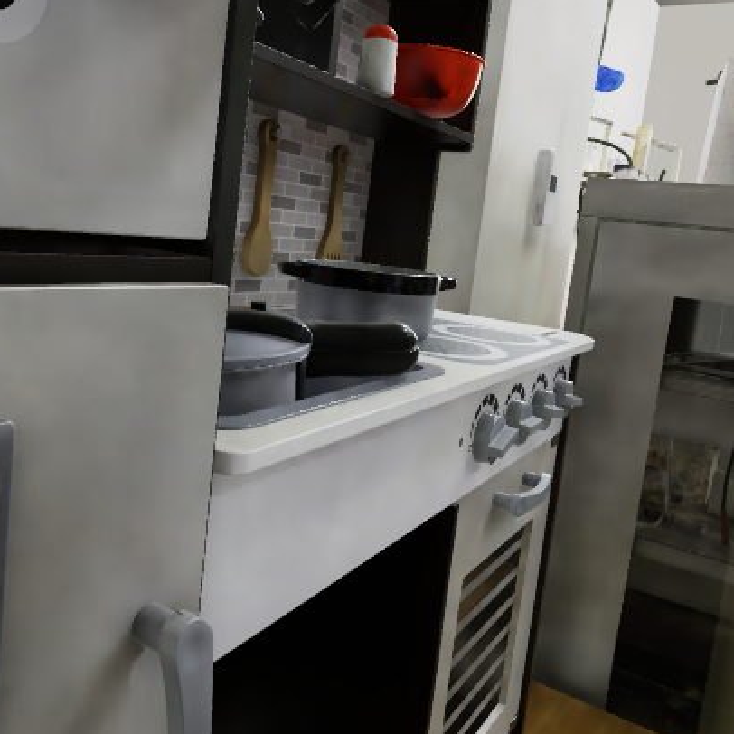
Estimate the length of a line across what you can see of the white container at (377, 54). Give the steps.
Actual size ≈ 5.6 cm
Edge pixels: (374, 91), (380, 25)
Apparent size = √((380 - 374)² + (91 - 25)²) = 66 px
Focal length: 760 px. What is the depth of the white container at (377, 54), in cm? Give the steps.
Distance = focal length · actual size / apparent size = 760 · 5.6 / 66 = 64.5 cm
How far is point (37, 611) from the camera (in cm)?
22.7
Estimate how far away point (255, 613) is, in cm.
35.2
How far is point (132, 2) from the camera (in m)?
0.23
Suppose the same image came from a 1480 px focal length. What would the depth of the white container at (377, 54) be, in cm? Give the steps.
Distance = focal length · actual size / apparent size = 1480 · 5.6 / 66 = 125.6 cm
